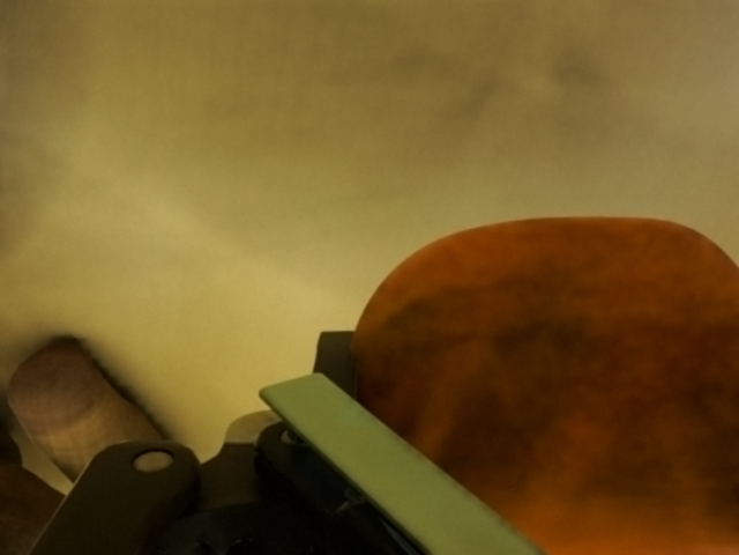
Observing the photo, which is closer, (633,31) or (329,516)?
(329,516)

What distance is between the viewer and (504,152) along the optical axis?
20.4 cm

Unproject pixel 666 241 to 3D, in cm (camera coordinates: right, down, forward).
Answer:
(4.3, -0.5, 12.9)

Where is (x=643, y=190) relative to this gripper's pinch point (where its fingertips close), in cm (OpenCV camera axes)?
(3.5, -3.8, 4.1)

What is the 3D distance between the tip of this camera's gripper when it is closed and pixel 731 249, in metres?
0.087

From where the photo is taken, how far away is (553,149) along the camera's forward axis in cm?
20.4

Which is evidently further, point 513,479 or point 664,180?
point 664,180

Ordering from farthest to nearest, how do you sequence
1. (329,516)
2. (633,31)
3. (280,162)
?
(280,162) → (633,31) → (329,516)

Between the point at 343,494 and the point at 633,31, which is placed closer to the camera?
the point at 343,494

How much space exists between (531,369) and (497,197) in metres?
0.101

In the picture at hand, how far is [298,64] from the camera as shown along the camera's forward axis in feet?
0.614

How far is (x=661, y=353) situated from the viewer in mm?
118

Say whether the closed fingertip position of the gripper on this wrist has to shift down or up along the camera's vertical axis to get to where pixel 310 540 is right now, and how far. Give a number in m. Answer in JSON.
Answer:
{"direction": "down", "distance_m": 0.018}

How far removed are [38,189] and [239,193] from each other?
0.048 meters

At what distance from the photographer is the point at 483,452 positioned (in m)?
0.121

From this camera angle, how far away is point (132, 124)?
19.9 centimetres

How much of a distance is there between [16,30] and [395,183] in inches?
3.48

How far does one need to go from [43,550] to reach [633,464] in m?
0.073

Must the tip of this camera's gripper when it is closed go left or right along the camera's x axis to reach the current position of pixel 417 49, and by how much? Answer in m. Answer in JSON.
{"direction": "left", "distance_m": 0.021}

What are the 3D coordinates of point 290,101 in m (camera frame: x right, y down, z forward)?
(-0.017, -0.039, 0.194)

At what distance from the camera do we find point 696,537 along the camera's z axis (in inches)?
4.74

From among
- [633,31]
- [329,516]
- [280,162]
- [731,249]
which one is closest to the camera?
[329,516]

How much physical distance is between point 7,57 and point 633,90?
133 mm

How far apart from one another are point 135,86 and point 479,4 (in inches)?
2.95

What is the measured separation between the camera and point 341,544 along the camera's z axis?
98 millimetres

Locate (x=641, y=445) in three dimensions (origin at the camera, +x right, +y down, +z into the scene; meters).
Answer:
(0.036, 0.022, 0.116)

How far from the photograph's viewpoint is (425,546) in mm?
85
